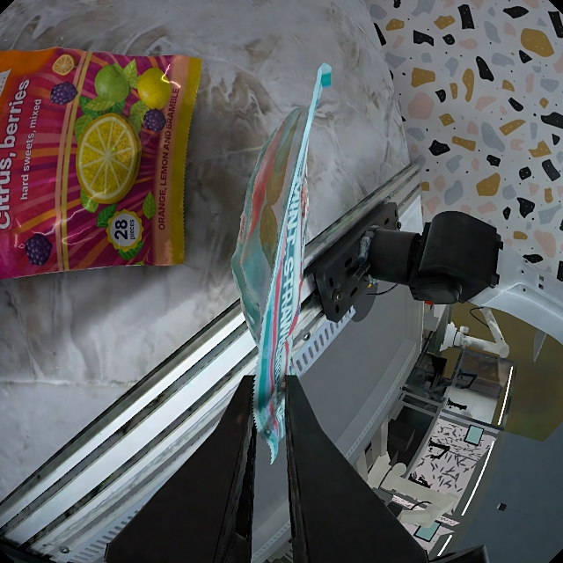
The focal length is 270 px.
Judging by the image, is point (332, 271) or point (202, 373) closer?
point (202, 373)

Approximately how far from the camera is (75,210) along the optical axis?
97 mm

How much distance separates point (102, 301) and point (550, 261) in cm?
72.8

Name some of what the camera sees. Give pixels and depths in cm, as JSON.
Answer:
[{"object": "teal snack bag", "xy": [265, 265], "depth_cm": 7.1}]

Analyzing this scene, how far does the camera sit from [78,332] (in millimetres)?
127

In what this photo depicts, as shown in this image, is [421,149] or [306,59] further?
[421,149]

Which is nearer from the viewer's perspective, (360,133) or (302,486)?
(302,486)

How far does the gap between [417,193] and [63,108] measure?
0.571 m

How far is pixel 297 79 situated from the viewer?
0.687 ft

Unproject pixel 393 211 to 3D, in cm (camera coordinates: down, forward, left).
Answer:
(-10.0, 35.2, -16.1)

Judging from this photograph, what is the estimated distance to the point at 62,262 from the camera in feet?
0.334

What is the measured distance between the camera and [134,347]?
155 mm

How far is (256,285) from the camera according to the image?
0.076m

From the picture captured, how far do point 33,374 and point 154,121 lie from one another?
165 millimetres

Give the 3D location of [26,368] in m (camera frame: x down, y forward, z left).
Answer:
(0.052, 0.102, 0.152)

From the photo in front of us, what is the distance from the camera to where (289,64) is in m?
0.198

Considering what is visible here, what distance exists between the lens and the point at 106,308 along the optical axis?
13.8cm
